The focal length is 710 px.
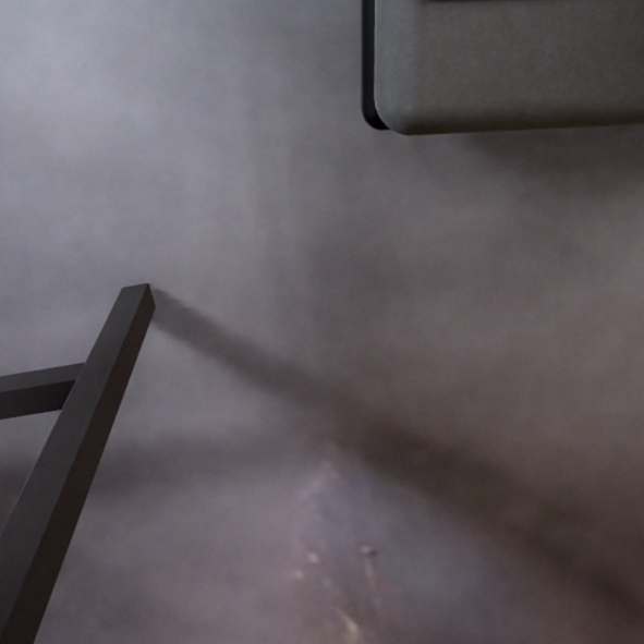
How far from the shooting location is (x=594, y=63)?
72.1 centimetres

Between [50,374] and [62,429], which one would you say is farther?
[50,374]

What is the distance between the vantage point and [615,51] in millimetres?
717

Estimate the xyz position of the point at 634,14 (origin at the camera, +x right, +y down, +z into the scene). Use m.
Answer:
(0.301, -0.296, 0.703)

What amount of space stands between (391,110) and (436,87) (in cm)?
4.9

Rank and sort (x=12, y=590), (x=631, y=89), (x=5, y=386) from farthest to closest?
(x=5, y=386), (x=631, y=89), (x=12, y=590)

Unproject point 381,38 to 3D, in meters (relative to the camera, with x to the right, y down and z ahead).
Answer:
(0.059, -0.283, 0.720)

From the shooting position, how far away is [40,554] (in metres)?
0.535

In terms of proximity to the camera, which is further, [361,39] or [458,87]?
[361,39]

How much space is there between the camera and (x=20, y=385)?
78.4cm

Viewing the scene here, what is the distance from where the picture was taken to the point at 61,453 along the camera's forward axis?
64.4cm

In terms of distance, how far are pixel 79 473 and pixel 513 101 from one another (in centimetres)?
55.6

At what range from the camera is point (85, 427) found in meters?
0.679

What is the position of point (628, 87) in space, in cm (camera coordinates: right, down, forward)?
(30.7, -23.6, 73.3)

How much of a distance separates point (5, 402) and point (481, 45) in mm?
628

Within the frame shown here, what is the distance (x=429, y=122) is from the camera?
2.434 feet

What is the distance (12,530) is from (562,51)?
2.184 feet

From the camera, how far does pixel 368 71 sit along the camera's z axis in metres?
0.800

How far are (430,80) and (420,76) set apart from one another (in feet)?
0.038

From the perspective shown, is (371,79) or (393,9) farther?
(371,79)

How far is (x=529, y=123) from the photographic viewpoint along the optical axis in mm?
755

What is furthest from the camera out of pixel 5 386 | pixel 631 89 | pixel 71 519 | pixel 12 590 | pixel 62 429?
pixel 5 386

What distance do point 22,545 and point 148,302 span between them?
485 mm
